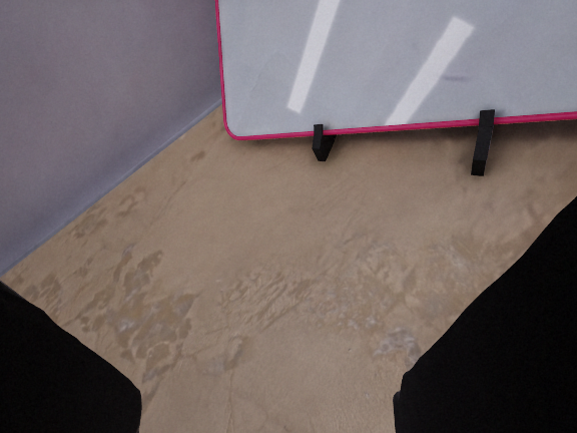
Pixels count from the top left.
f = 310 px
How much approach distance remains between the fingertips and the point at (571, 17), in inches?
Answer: Along where the gripper points, the separation between its tips and the point at (571, 17) is 5.4 inches.
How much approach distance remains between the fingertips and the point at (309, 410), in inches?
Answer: Along where the gripper points, the separation between its tips and the point at (309, 410) is 6.3 inches.
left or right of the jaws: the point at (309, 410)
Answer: To line up with the point at (309, 410), the gripper must shift right.
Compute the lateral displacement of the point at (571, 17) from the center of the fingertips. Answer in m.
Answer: With respect to the gripper tips, the lateral displacement of the point at (571, 17) is 0.204 meters to the right.
